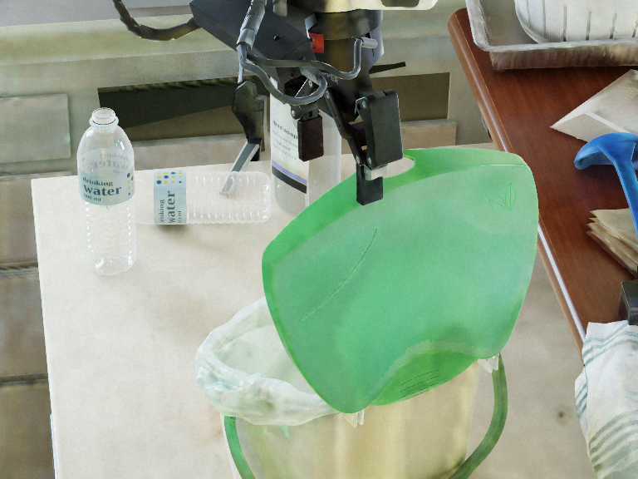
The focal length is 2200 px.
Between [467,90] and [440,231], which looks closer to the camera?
[440,231]

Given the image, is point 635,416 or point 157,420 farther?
point 157,420

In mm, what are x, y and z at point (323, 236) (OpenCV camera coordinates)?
(4, -2, 1844)

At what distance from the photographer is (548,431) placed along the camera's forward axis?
2265 mm

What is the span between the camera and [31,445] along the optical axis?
332.0 cm

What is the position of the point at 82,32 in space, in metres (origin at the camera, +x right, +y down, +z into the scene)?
(-0.310, -0.272, 2.889)

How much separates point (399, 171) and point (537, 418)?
465 millimetres

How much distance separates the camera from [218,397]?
1986mm

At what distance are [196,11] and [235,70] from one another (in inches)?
49.64

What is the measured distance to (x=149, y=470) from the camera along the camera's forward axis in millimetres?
2211

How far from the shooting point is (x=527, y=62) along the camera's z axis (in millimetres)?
2503

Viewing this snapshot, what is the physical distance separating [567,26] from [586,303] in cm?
42.9

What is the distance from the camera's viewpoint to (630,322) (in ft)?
6.930

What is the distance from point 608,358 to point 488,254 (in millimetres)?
224

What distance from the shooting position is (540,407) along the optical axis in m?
2.294

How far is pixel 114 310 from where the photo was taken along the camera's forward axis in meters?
2.417

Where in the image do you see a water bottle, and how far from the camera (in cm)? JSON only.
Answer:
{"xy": [100, 238], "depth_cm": 242.9}

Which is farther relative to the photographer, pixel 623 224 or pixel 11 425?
pixel 11 425
